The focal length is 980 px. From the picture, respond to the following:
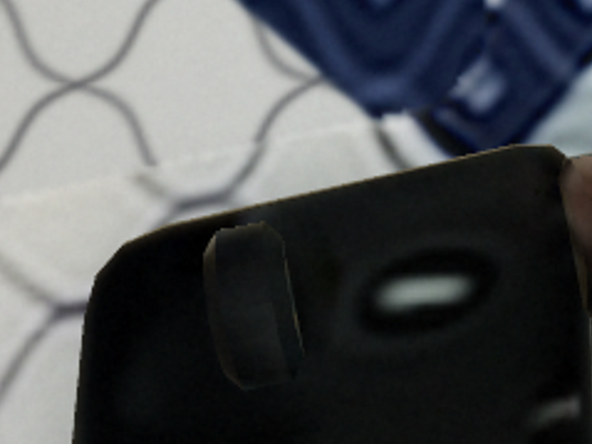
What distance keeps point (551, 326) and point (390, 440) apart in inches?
0.96

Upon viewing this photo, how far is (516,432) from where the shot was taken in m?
0.119

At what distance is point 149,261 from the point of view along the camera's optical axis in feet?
0.414

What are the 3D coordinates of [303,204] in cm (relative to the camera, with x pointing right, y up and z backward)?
(0.1, 0.2, -12.7)

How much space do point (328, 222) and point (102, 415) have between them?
0.119 feet

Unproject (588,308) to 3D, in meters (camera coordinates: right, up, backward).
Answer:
(0.037, -0.011, -0.121)

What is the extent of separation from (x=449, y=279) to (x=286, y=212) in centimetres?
2.3

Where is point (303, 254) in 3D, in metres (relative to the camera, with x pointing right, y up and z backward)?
(0.001, -0.004, -0.124)

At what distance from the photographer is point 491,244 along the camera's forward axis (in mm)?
121

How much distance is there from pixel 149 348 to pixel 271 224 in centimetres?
2.1

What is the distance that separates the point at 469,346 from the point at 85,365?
0.048 m

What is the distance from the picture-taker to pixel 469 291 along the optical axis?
0.121 metres

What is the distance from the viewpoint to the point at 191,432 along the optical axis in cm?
12.3

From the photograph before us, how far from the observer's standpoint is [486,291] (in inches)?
4.77

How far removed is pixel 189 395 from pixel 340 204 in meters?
0.030

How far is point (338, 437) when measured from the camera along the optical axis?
0.399ft

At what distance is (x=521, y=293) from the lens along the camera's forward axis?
0.396 ft

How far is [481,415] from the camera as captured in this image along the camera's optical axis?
120 millimetres
